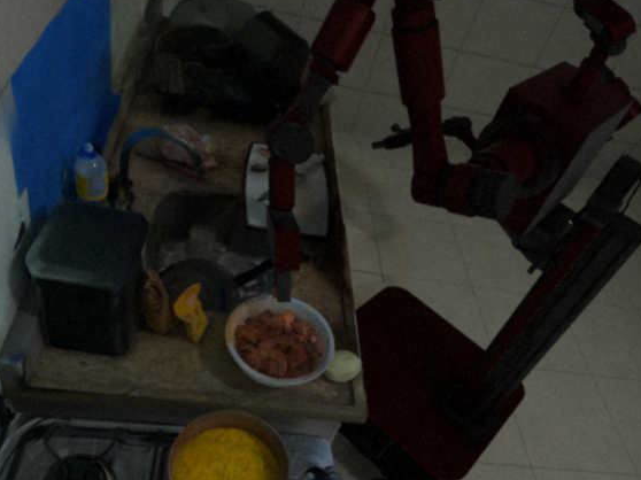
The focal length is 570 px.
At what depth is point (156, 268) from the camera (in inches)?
55.67

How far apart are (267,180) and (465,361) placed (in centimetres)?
96.2

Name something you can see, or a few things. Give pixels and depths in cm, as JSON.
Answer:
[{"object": "stove grate", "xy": [58, 458], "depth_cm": 83.7}, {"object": "black bin", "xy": [85, 270], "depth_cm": 87.2}, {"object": "dark pot", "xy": [259, 43], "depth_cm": 155.9}, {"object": "black dish rack", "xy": [186, 103], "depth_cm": 161.1}]

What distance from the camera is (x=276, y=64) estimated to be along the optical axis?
155.7cm

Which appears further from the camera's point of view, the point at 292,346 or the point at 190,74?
the point at 190,74

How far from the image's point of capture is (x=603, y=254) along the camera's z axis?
1.279 meters

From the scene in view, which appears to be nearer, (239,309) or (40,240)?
(40,240)

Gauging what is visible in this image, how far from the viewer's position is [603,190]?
4.067 feet

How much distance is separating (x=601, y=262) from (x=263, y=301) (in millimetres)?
766

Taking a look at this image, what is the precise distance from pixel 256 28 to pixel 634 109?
1019 mm

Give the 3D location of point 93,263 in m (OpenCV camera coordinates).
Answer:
(-0.358, 0.037, 0.886)

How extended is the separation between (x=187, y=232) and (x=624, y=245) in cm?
104.3

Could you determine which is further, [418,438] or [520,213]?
[418,438]

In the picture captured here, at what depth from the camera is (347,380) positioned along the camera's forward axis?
108.6cm

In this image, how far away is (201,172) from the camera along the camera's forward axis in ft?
3.687

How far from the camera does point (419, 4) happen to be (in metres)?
0.874

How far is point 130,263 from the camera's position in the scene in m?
0.910

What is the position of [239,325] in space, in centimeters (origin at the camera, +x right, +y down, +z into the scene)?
(-15.6, 16.5, 108.4)
